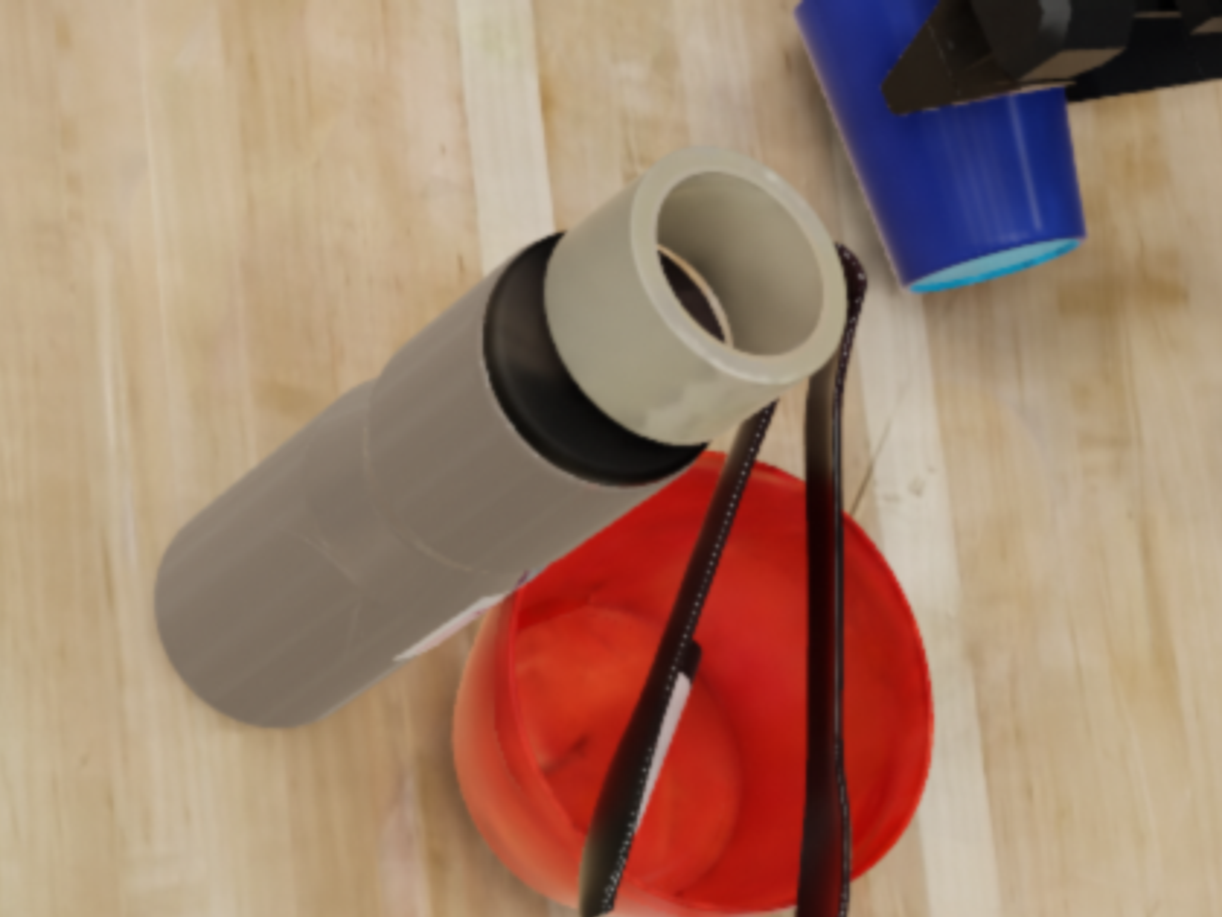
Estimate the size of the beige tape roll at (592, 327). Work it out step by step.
Real size ≈ 7.5 cm
Edge pixels: (573, 380), (814, 212)
Apparent size = √((814 - 573)² + (380 - 212)²) = 294 px
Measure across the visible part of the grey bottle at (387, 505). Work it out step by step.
Real size ≈ 7.0 cm
Edge pixels: (317, 413), (474, 617)
Apparent size = √((474 - 317)² + (617 - 413)²) = 257 px
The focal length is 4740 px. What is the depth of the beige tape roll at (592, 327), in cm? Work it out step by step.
Distance from the camera = focal length × real size / apparent size = 4740 × 7.5 / 294 = 120.9 cm
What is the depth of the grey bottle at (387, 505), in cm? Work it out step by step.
Distance from the camera = focal length × real size / apparent size = 4740 × 7.0 / 257 = 129.1 cm
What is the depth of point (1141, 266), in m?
1.579
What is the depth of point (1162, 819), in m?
1.512
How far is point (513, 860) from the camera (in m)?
1.378
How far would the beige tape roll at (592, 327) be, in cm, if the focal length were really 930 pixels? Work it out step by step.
Distance from the camera = focal length × real size / apparent size = 930 × 7.5 / 294 = 23.7 cm
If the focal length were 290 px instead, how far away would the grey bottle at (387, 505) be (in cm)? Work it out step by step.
Distance from the camera = focal length × real size / apparent size = 290 × 7.0 / 257 = 7.9 cm
